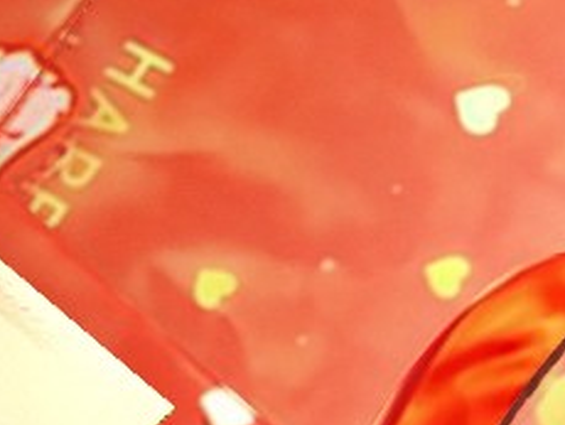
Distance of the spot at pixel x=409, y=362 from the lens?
The depth is 70.7 cm.
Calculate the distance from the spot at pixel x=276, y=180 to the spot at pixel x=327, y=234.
approx 1.4 cm
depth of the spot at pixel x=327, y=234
It's roughly 72.0 cm from the lens.
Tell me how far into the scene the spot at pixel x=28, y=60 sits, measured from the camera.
74.0 cm or so.
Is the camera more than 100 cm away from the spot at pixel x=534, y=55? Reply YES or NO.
NO
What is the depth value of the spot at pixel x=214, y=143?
The depth is 73.1 cm.
